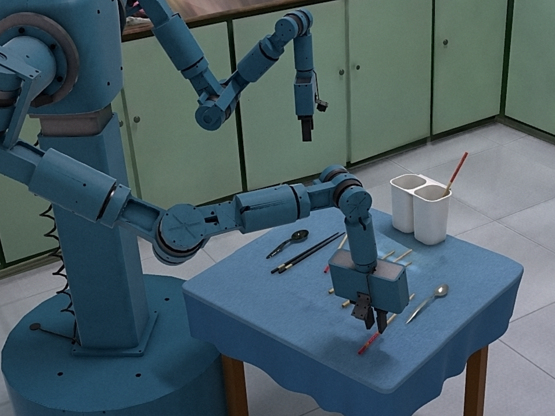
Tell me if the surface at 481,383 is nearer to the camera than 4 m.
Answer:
Yes.
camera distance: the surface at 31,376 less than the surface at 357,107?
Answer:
Yes.
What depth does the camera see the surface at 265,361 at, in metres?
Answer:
1.67 m.
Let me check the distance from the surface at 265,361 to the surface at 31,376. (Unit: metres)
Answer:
0.58 m.
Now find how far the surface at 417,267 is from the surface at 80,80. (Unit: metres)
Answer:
0.82 m.
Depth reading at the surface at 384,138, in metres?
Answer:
3.42 m.
